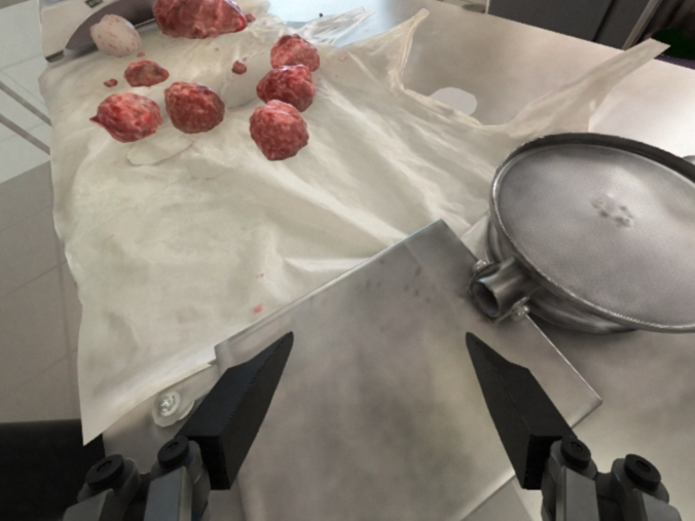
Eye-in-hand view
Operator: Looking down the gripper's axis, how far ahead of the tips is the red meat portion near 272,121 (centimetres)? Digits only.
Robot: 20.0
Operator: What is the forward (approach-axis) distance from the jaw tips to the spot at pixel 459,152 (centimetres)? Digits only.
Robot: 20.1
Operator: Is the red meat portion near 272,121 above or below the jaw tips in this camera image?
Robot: above
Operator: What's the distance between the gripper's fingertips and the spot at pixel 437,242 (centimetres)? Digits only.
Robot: 10.1
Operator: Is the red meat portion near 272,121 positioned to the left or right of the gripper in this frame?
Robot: left
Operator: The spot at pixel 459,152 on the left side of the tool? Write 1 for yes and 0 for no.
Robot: 0
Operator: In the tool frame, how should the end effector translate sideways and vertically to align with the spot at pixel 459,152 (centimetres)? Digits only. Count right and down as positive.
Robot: (9.1, -10.1)
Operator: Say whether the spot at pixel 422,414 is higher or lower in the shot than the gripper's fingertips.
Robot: lower
